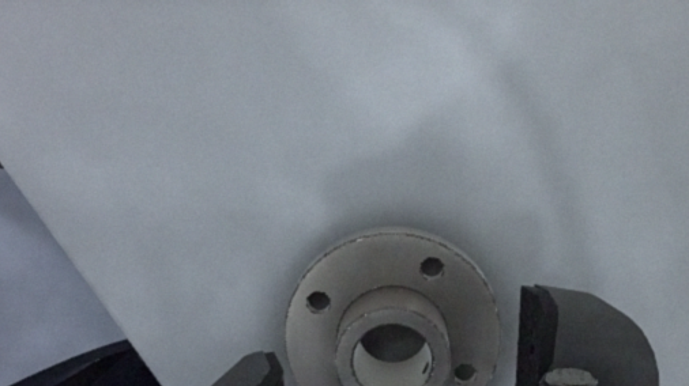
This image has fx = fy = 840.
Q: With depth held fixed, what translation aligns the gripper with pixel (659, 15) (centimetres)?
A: right 6.1, up 8.0
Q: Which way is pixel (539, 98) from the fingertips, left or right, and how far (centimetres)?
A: right 3.4
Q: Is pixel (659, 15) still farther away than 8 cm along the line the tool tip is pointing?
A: nope
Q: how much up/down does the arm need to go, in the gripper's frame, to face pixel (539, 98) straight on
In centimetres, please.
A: up 6.1
